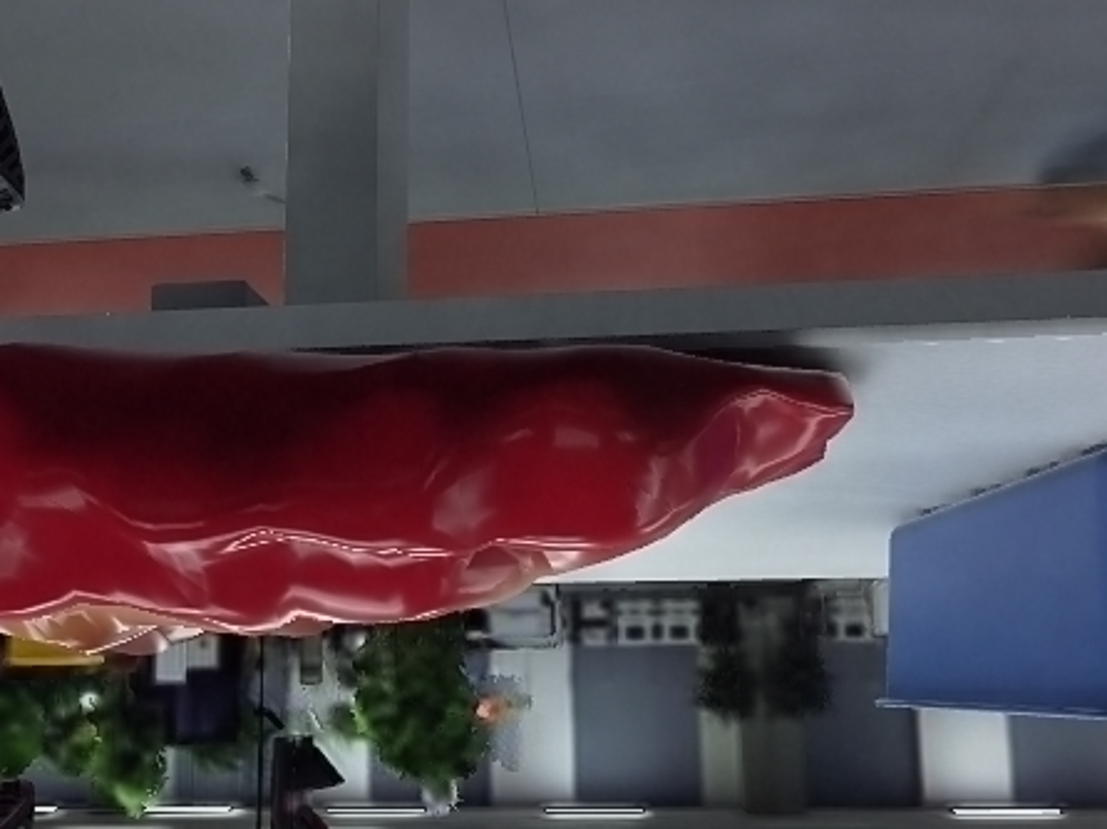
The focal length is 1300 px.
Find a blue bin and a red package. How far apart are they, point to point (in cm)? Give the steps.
Blue bin: at (1036, 591), depth ≈ 37.9 cm
Red package: at (261, 537), depth ≈ 21.6 cm
Offset in the image plane ≈ 20.0 cm
Depth offset = 37.9 - 21.6 = 16.3 cm
Straight-line distance = sqrt(offset in the image plane^2 + depth offset^2) = sqrt(20.0^2 + 16.3^2) = 25.8 cm
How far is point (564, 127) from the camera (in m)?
2.084
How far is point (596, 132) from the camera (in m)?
2.106
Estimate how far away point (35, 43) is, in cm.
177.1
